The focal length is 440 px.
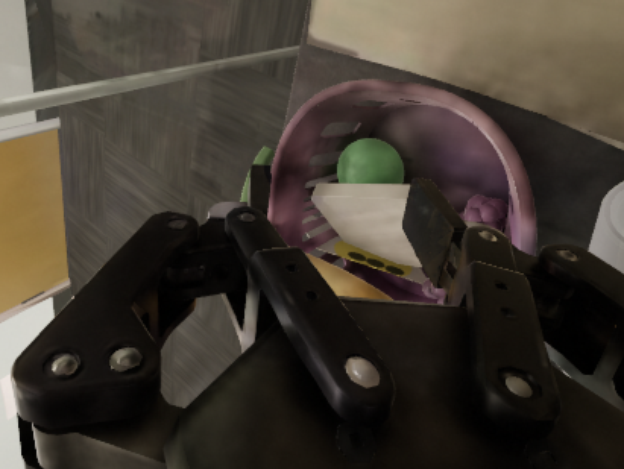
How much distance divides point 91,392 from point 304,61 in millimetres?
333

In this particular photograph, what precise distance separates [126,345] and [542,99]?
28.2cm

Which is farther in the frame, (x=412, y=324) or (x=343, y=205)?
(x=343, y=205)

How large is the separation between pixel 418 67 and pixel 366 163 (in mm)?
77

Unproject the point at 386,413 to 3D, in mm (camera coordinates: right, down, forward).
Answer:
(10, 26, 76)

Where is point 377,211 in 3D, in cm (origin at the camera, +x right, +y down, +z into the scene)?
(4.2, -1.9, 31.4)

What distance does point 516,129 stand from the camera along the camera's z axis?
0.29m

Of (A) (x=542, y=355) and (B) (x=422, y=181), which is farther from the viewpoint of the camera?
(B) (x=422, y=181)

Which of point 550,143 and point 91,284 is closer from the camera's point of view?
point 91,284

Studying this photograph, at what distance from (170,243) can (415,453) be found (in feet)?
0.21

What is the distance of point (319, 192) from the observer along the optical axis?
326 millimetres

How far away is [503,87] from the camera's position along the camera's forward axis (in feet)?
0.94

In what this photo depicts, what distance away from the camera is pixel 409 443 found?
7.7cm

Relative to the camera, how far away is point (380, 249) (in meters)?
0.36

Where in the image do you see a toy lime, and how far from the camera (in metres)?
(381,164), 0.311 metres

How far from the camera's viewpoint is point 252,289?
0.343 ft

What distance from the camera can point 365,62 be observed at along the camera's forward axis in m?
0.33

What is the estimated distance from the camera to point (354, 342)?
0.272 ft
